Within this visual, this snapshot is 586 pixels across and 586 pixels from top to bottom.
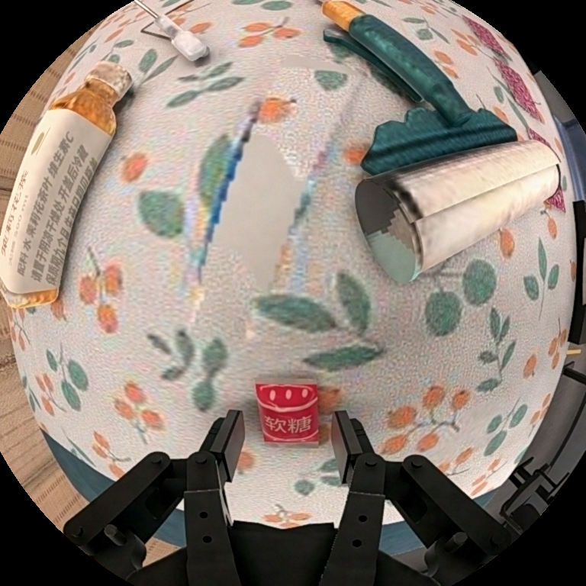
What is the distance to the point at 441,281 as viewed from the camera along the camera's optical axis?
11.9cm

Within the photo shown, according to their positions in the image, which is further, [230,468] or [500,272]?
[500,272]

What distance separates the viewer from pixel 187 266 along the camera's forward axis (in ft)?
0.39

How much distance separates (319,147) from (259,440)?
7.33 inches

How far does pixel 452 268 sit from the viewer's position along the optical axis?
4.66 inches

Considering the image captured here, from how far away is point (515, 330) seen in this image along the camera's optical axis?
4.83 inches

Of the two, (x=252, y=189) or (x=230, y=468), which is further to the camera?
(x=252, y=189)

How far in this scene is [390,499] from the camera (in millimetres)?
61

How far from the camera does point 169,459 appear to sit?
65mm

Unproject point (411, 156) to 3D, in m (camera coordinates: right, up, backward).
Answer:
(0.059, 0.068, -0.090)

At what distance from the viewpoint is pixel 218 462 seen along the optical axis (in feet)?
0.24

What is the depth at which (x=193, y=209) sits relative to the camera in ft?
0.38

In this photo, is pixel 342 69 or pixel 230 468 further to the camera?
pixel 342 69

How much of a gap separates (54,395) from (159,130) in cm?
27.7

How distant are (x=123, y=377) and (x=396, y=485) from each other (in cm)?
17.5

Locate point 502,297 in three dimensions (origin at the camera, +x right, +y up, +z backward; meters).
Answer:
(0.155, -0.003, -0.120)

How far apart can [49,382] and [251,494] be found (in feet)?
0.77
